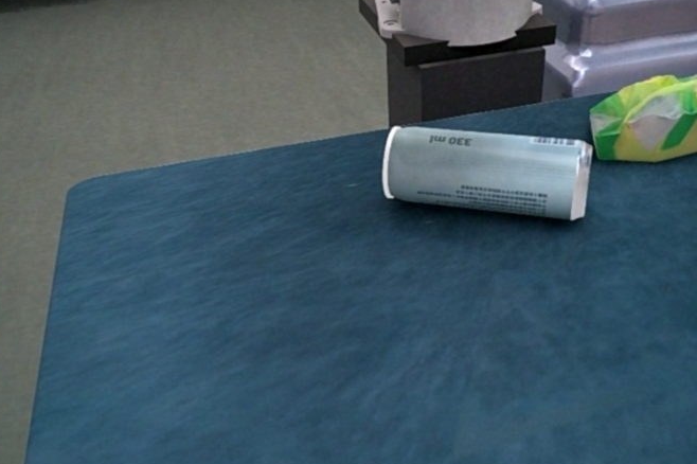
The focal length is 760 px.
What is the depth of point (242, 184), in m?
0.61
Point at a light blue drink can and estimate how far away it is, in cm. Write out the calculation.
Pixel: (513, 188)
Edges: (383, 158), (588, 181)
Size in pixels = sqrt((588 - 383)**2 + (181 - 158)**2) = 206 px
True size ~ 14.1 cm
Depth = focal length * true size / size in pixels = 760 * 14.1 / 206 = 52.0 cm
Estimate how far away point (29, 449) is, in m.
0.40
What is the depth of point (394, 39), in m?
0.82
